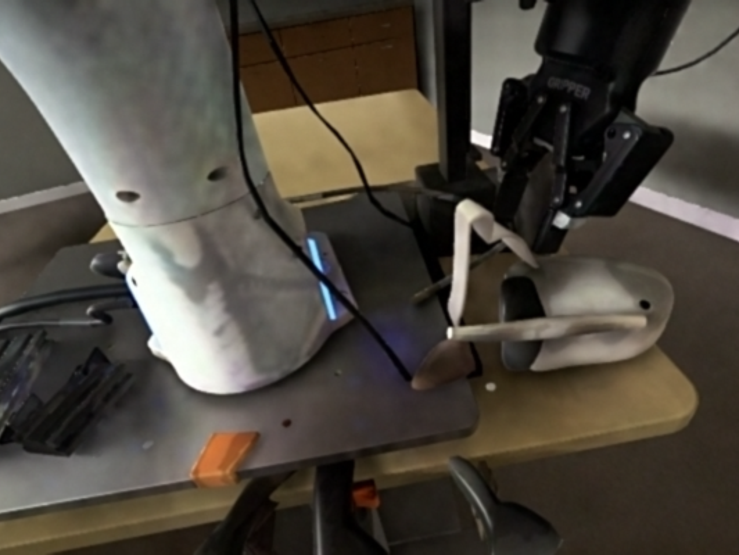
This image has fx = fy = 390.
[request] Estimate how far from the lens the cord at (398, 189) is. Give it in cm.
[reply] Depth: 43.6 cm.
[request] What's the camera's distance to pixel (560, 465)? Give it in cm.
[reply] Around 96.3 cm.
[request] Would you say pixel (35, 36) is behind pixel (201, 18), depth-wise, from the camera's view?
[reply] No.
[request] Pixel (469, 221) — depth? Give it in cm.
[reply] Roughly 26.1 cm.
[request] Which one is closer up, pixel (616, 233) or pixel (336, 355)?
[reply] Pixel (336, 355) is closer.
